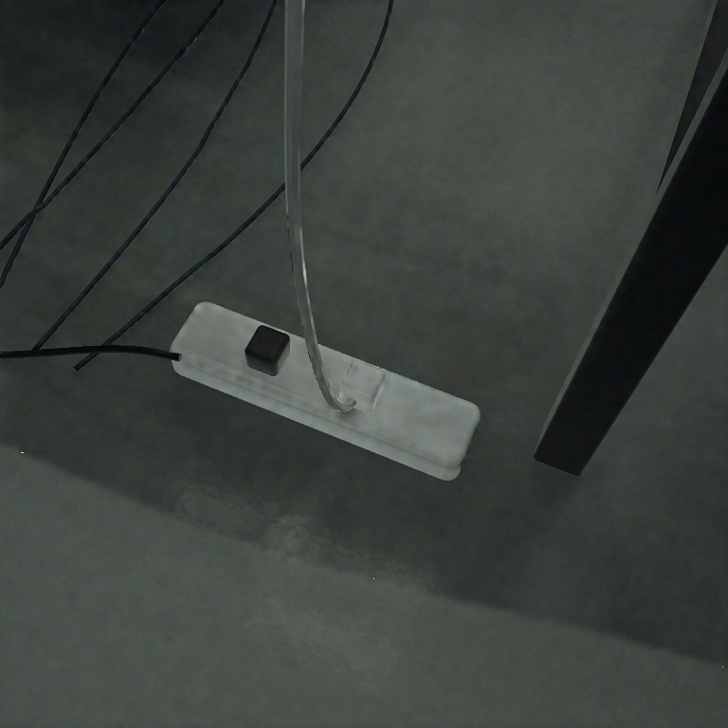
Please tell me the depth of the surface at 230,221 as seen from the camera. Give it in cm. -> 80.7 cm
Measure how much further back the surface at 72,132 is relative to the surface at 463,689. Give it in cm. -> 25.2 cm
Length of the straight line joining the surface at 559,660 and the surface at 72,132 in cm? -> 65.2 cm
Which is the far one, the surface at 167,235 or the surface at 375,698? -> the surface at 167,235
Find out if the surface at 135,481 is farther than 32 cm from the camera
True or false? -> true
how far away is the surface at 559,660 from the camera in this shot
Give it in cm. -> 61.7 cm
how far is it the surface at 135,481 to the surface at 375,698
Give it in cm. -> 24.1 cm
